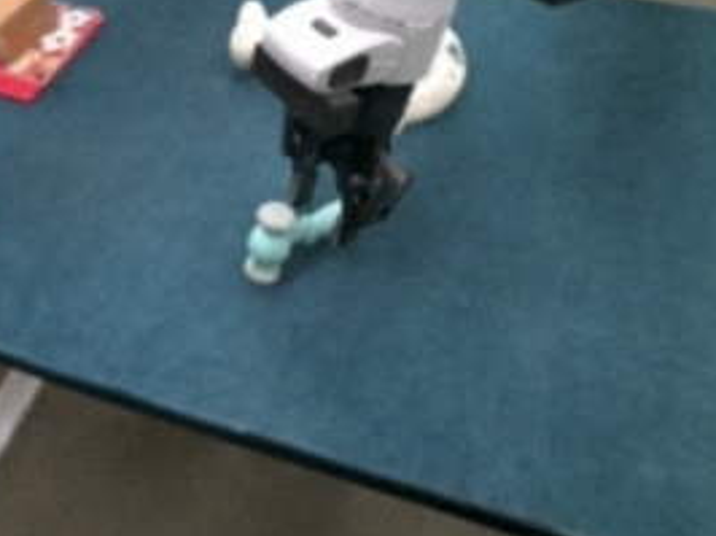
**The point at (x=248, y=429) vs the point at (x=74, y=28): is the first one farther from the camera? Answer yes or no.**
no

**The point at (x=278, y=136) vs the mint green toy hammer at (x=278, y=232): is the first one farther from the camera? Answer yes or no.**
yes

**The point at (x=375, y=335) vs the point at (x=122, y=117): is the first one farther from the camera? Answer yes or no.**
no

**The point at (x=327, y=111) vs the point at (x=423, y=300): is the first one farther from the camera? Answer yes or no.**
no

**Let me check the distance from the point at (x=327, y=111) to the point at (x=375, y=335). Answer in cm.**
21.5 centimetres

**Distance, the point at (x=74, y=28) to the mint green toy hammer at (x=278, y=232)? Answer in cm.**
46.3 centimetres

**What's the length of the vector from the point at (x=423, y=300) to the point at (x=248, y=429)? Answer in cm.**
19.7 centimetres

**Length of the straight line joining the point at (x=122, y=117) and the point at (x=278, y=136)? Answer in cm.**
17.8 centimetres

